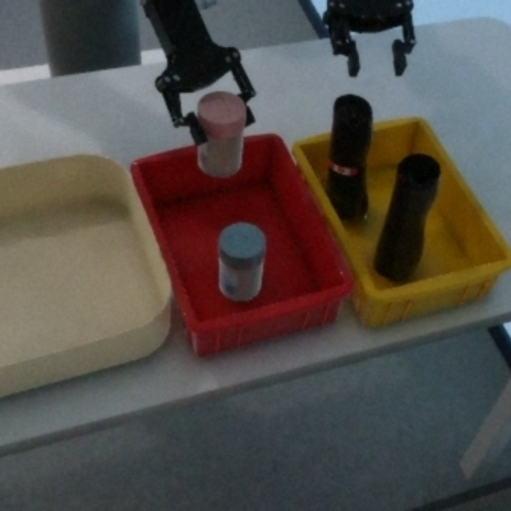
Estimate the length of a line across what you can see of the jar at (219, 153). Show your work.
Real size ≈ 4.6 cm
Opposite edges: (198, 153), (241, 153)
Apparent size = 241 - 198 = 43 px
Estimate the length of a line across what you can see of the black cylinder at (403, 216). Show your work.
Real size ≈ 4.3 cm
Opposite edges: (386, 212), (425, 222)
Apparent size = sqrt((425 - 386)^2 + (222 - 212)^2) = 40 px
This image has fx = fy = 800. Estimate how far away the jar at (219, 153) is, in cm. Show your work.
Depth = focal length * real size / apparent size = 800 * 4.6 / 43 = 85.6 cm
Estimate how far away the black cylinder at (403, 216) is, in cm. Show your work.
Depth = focal length * real size / apparent size = 800 * 4.3 / 40 = 86.0 cm
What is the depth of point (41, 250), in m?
0.904
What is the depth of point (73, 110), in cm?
105.4
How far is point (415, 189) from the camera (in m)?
0.805
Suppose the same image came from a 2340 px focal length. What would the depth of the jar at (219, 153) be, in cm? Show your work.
Depth = focal length * real size / apparent size = 2340 * 4.6 / 43 = 250.3 cm
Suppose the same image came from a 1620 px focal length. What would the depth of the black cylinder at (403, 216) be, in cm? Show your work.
Depth = focal length * real size / apparent size = 1620 * 4.3 / 40 = 174.2 cm
